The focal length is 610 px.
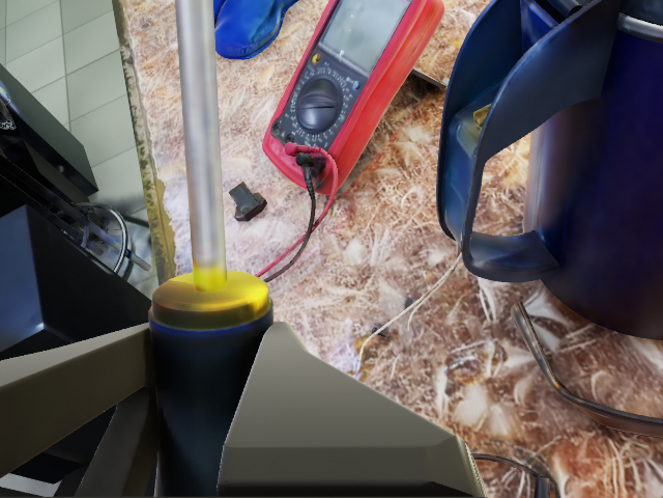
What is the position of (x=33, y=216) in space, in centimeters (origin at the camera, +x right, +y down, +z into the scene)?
(-54.5, -6.0, 111.0)

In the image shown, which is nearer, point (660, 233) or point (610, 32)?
point (610, 32)

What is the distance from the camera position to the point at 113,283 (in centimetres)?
129.3

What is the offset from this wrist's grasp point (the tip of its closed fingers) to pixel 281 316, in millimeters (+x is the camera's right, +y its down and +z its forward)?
(-16, 30, 332)

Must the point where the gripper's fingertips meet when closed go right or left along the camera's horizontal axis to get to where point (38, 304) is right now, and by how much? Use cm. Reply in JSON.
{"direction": "left", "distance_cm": 44.8}

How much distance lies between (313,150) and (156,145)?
210 millimetres

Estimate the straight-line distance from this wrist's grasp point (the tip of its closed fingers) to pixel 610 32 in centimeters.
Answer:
18.8

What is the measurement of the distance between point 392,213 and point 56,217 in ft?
5.134

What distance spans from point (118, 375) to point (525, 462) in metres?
0.317

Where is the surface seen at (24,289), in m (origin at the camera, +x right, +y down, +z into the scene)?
(-0.507, 0.068, 1.001)

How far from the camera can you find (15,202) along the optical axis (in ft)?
5.956

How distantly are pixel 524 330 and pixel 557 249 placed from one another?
52mm

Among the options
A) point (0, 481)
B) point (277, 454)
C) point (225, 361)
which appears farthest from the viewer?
point (0, 481)

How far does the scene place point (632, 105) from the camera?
0.786 ft

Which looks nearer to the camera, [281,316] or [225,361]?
[225,361]

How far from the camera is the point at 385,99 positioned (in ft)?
1.490

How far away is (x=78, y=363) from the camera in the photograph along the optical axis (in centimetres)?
8.1

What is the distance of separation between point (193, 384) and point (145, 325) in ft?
0.052

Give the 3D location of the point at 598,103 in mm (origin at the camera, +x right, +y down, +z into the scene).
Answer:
(111, -61, 252)

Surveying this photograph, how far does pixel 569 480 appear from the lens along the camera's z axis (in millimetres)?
344

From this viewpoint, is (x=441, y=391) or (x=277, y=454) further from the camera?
(x=441, y=391)

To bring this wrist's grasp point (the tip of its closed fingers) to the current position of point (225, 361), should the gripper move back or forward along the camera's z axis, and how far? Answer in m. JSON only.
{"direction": "back", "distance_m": 0.018}

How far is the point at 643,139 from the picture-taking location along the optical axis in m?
0.248

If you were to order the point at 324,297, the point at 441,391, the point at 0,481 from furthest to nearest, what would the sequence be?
the point at 0,481, the point at 324,297, the point at 441,391

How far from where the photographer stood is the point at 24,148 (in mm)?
1845

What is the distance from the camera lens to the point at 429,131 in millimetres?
499
